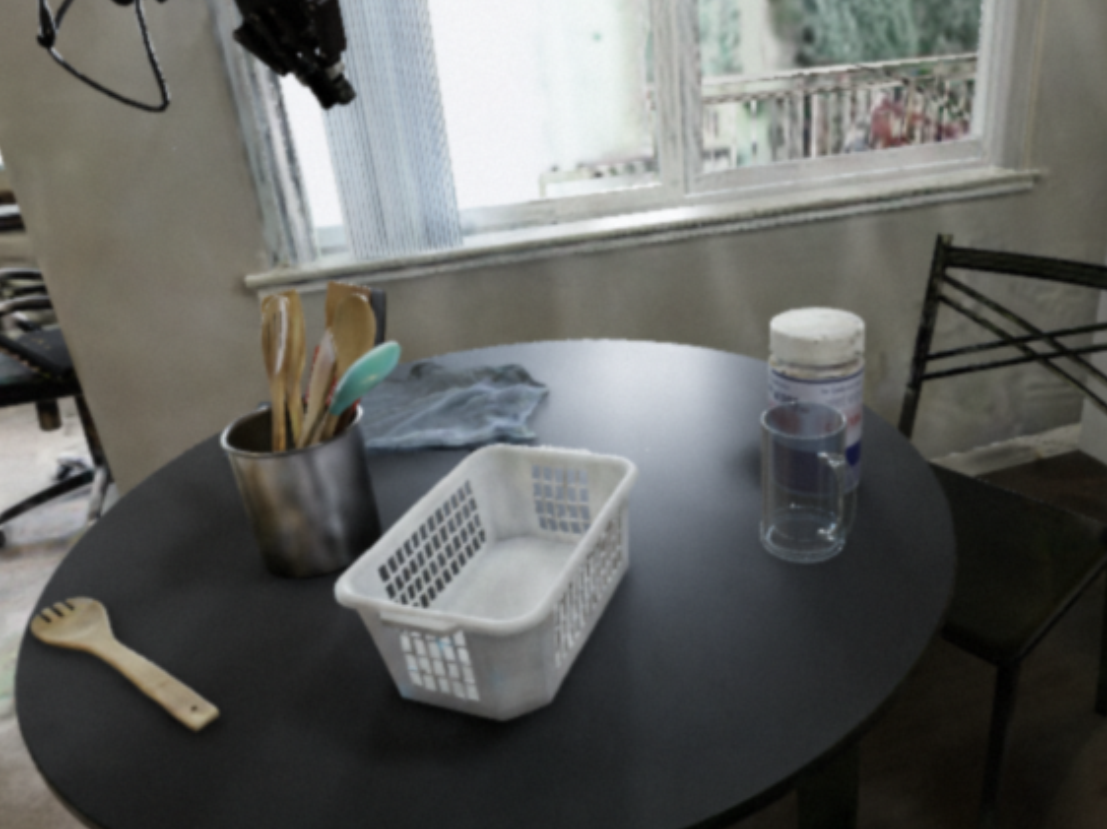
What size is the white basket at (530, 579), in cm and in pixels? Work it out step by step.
True span: about 30.5 cm
Opposite edges: (397, 685), (630, 462)
Apparent span = sqrt((630 - 397)^2 + (685 - 462)^2) = 323 px
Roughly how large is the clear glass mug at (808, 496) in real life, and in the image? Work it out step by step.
True span: about 17.1 cm
Opposite edges: (808, 401), (808, 562)
Apparent span = 562 - 401 = 161 px
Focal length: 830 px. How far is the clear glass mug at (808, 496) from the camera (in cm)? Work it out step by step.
Distance from the camera = focal length * true span / apparent span = 830 * 17.1 / 161 = 88.2 cm
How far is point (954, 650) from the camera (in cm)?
178.8
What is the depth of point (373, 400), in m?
1.328
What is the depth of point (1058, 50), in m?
2.045
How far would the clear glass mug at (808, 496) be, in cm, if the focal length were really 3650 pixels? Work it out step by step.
Distance from the camera = focal length * true span / apparent span = 3650 * 17.1 / 161 = 387.7 cm
